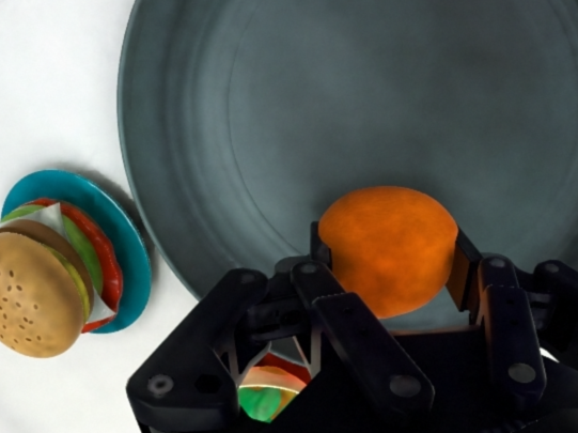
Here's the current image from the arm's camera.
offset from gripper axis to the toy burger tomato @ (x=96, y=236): left by 5.3in, down by 0.2in
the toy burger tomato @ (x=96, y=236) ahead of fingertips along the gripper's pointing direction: 0.3in
